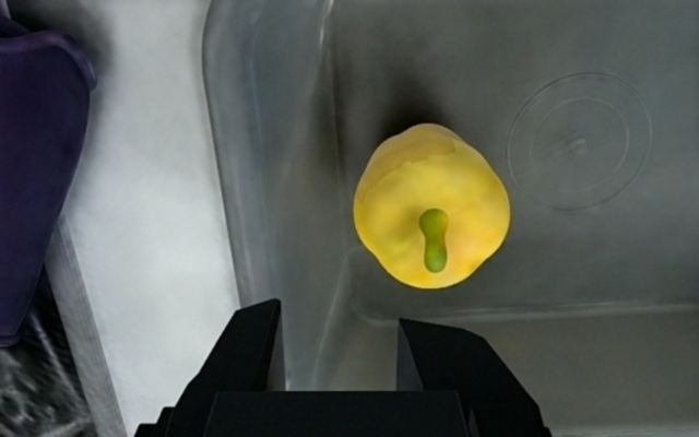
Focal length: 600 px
In the comparison between pixel (502, 303) and the yellow bell pepper at (441, 207), the closer to the camera is the yellow bell pepper at (441, 207).
As for pixel (158, 39) and pixel (370, 86), the farther away is pixel (370, 86).
The nearer to the camera, of pixel (229, 134) and pixel (421, 6), is pixel (229, 134).
From where the picture was taken, pixel (445, 13) is about 216 millimeters away.
A string stretched from pixel (421, 6) to the yellow bell pepper at (441, 207) would measure 77 millimeters.
Seen from the camera, pixel (495, 51) lies at a depth of 221 millimeters.
The estimated distance from pixel (495, 51) to pixel (445, 13) is 24 millimeters.
